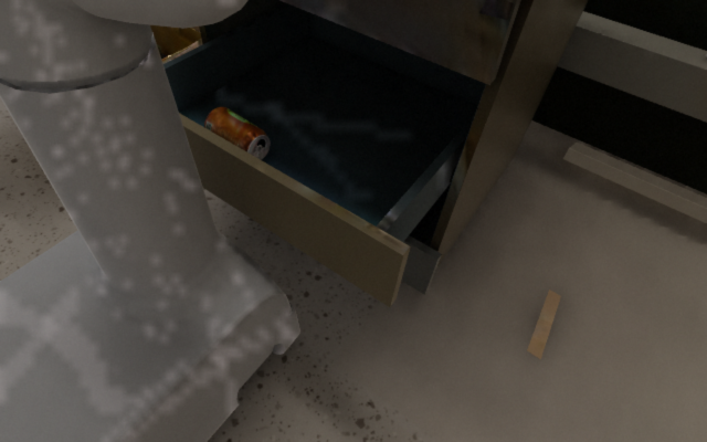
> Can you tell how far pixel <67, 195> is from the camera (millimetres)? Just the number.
492
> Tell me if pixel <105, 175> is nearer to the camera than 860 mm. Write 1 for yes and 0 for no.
1
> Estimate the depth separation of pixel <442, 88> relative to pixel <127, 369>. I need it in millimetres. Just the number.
400
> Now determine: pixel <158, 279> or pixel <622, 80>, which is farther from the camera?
pixel <622, 80>
